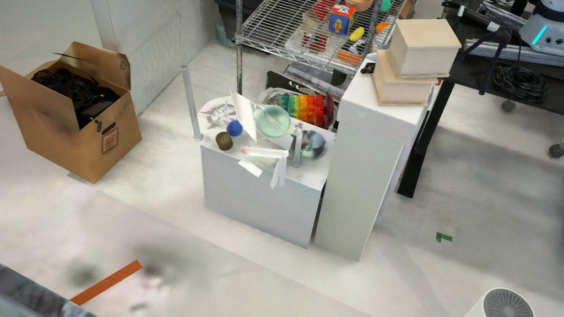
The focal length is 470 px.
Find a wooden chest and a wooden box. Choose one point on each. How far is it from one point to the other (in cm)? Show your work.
Wooden chest: at (412, 54), depth: about 130.5 cm
Wooden box: at (406, 89), depth: about 139.7 cm
Difference in the image plane: about 8.6 cm
Depth difference = 139.7 - 130.5 = 9.2 cm
Total distance = sqrt(difference in the image plane^2 + depth difference^2) = sqrt(8.6^2 + 9.2^2) = 12.6 cm
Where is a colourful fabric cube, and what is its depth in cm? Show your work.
Location: (340, 20)
Edges: (338, 34), (344, 4)
Apparent size = sqrt((344 - 338)^2 + (34 - 4)^2) = 31 px
True size: about 12.1 cm
Depth = focal length * true size / apparent size = 470 * 12.1 / 31 = 183.5 cm
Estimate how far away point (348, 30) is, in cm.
185.4
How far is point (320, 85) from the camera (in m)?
2.491
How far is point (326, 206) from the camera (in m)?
1.849
